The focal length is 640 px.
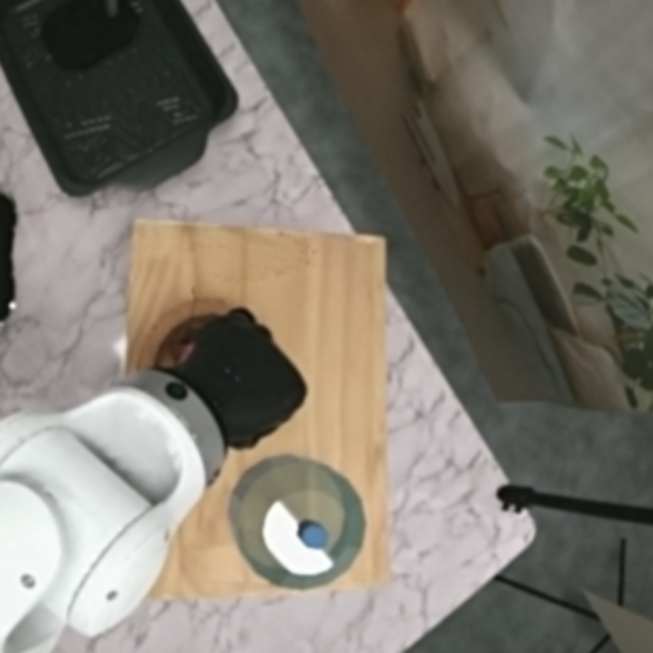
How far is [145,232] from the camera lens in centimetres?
59.3

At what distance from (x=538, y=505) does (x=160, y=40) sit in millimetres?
806

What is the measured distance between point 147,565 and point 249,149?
2.102ft

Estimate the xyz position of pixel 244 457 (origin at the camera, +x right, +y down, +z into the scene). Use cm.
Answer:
(-7.9, 12.2, 58.9)

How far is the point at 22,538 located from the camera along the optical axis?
0.241 m

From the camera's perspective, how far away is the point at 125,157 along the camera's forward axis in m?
0.775

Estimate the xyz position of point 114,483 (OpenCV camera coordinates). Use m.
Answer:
(-0.104, 0.074, 0.290)

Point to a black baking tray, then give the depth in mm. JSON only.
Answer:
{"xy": [162, 75], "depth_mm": 799}

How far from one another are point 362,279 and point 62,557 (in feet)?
1.456

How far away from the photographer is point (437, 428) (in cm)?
83.1

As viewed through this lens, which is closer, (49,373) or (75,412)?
(75,412)

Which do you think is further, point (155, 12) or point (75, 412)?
point (155, 12)

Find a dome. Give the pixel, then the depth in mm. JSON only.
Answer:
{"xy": [284, 530], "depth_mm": 498}

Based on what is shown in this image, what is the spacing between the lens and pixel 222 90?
2.526 feet

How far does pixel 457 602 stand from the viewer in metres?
0.805

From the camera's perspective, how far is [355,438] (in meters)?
0.616

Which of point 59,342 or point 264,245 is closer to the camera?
point 264,245

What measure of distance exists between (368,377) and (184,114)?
43.8 cm

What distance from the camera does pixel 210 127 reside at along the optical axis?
749mm
